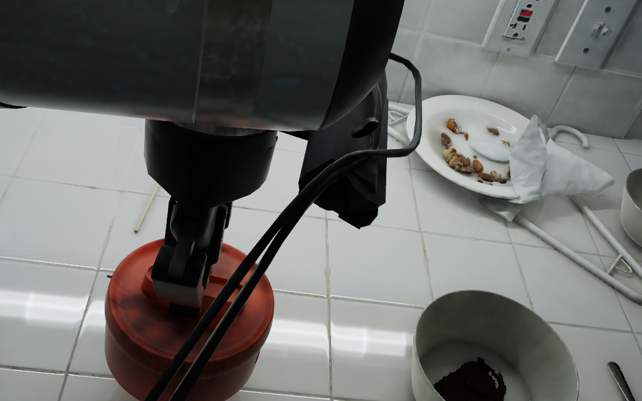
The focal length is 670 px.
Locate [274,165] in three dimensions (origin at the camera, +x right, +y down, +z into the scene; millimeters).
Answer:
(-55, -42, 794)

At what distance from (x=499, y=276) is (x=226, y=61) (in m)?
0.586

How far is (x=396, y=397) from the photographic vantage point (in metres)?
0.594

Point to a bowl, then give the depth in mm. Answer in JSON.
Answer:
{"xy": [509, 327], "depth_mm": 626}

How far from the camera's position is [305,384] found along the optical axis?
586 millimetres

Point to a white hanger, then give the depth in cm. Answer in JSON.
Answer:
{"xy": [563, 249], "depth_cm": 77.8}

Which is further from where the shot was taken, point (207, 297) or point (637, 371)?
point (637, 371)

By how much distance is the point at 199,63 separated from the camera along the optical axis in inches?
8.27

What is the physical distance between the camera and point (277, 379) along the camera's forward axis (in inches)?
22.98

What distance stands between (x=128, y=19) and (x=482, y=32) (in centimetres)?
74.9

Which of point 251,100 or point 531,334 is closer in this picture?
point 251,100

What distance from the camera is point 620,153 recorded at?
0.970 m

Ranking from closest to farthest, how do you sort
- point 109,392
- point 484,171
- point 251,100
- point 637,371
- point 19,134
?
point 251,100 < point 109,392 < point 637,371 < point 19,134 < point 484,171

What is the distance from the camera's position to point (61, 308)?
1.942ft

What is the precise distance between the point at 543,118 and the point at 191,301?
712 millimetres

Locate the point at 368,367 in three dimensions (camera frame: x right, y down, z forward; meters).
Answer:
(0.044, 0.153, 0.612)

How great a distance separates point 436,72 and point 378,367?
458 millimetres

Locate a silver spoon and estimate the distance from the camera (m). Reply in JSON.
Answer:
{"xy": [624, 386], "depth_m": 0.648}

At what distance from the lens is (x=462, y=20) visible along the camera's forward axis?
863mm

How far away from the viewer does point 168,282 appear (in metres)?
0.379

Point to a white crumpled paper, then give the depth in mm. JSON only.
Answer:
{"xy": [530, 178], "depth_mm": 799}
